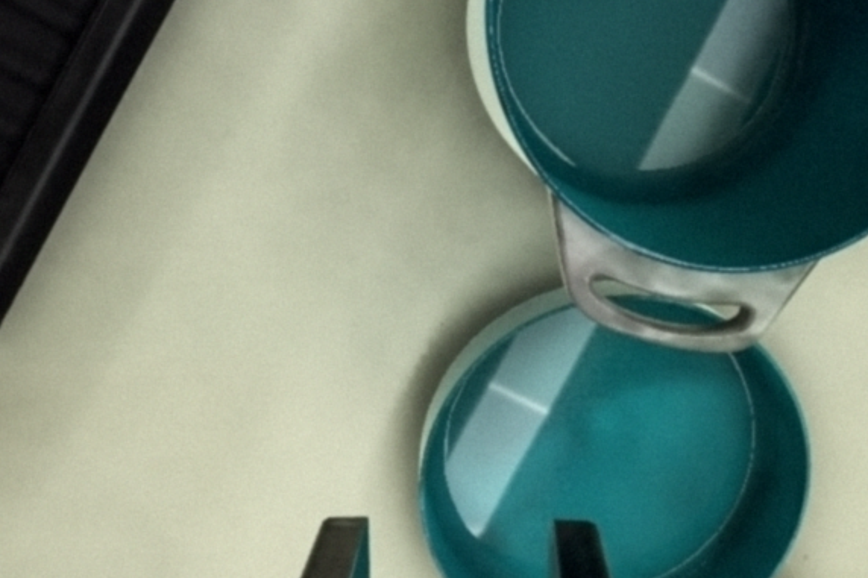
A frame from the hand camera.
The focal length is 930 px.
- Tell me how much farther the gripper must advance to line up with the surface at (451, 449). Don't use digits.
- fifteen centimetres
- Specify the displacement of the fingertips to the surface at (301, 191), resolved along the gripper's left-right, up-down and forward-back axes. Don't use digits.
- left five centimetres, then up four centimetres, then forward fourteen centimetres
